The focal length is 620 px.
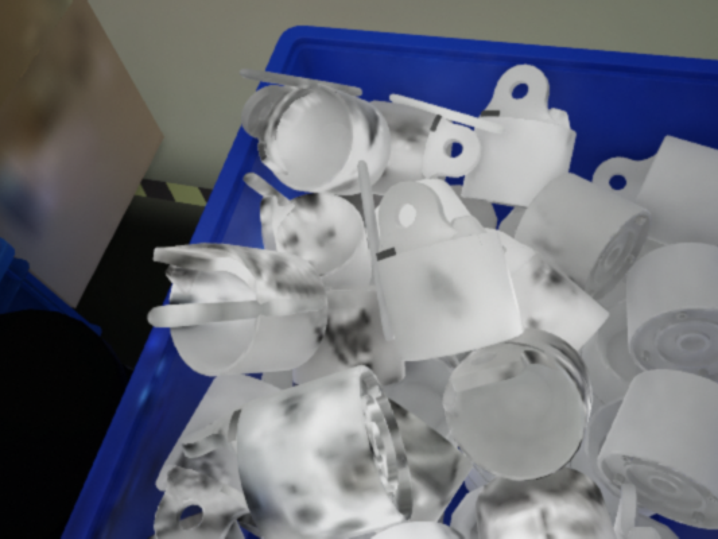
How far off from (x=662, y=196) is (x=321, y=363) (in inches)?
13.49

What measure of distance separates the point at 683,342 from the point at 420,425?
255 mm

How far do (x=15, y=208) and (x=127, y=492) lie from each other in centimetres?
84.5

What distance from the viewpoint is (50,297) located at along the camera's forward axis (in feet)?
3.805

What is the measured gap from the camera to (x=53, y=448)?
0.679 m

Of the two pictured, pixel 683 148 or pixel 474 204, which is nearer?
pixel 683 148

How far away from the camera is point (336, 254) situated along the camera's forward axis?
2.113 feet

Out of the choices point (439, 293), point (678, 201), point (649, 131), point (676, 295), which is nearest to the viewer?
point (439, 293)

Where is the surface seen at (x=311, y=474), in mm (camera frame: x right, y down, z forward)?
(-26, 115, 349)

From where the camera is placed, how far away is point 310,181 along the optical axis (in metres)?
0.601

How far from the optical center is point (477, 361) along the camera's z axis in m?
0.428

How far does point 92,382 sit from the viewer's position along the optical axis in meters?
0.714

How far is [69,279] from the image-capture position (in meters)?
1.293

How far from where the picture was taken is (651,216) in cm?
58.2

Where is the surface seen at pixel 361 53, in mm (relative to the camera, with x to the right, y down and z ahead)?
(3, -219, 632)

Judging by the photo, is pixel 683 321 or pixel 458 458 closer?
pixel 458 458

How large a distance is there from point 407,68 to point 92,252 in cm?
96.8

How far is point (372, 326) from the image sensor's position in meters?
0.504

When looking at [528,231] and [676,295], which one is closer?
[676,295]

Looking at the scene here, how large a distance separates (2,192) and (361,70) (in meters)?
0.761

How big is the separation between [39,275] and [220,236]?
83.5 centimetres

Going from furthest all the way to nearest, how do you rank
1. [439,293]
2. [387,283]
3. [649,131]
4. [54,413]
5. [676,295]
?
[54,413] > [649,131] > [676,295] > [387,283] > [439,293]

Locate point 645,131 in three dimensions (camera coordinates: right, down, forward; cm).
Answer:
(28.6, -13.8, 62.8)
